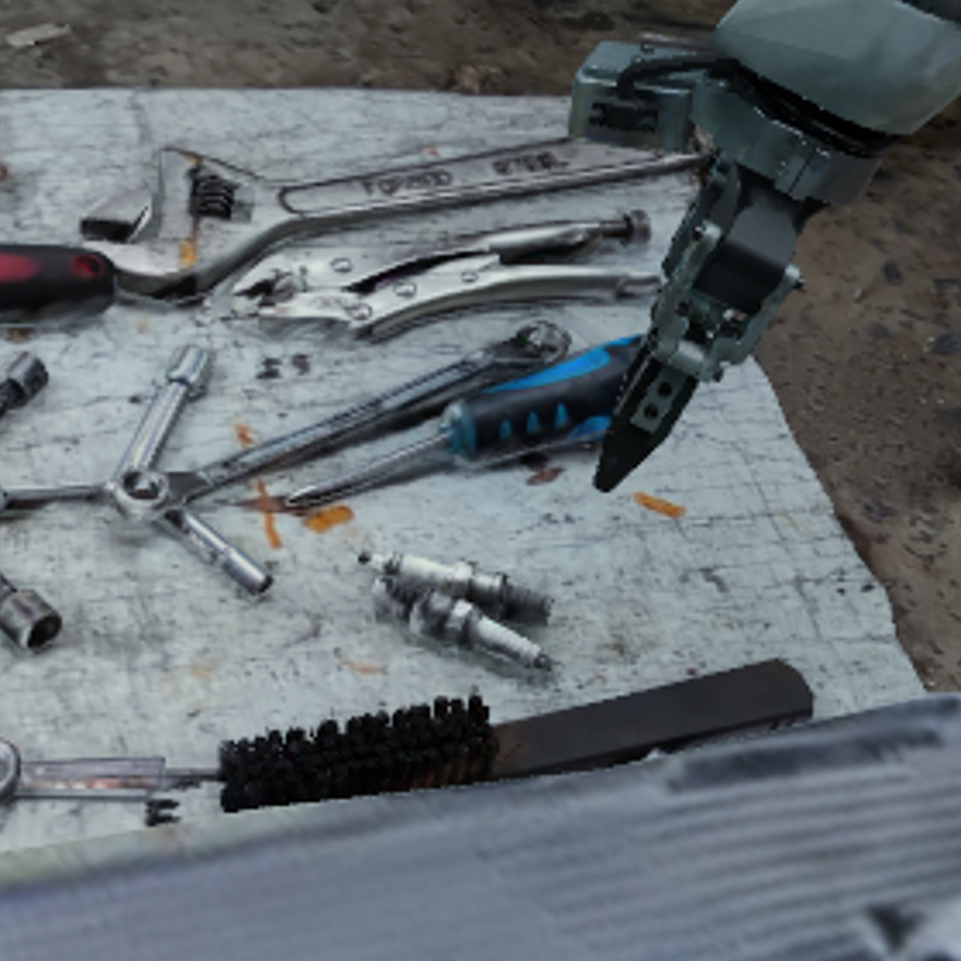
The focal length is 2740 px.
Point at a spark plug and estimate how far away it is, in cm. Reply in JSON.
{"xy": [528, 611], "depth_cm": 108.4}
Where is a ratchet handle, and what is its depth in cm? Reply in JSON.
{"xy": [18, 287], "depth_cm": 117.7}
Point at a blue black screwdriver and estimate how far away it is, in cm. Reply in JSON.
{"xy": [587, 377], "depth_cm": 114.9}
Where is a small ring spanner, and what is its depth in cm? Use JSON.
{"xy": [98, 769], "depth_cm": 102.6}
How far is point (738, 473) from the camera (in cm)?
115.2
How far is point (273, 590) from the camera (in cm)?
110.0
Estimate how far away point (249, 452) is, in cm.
113.3
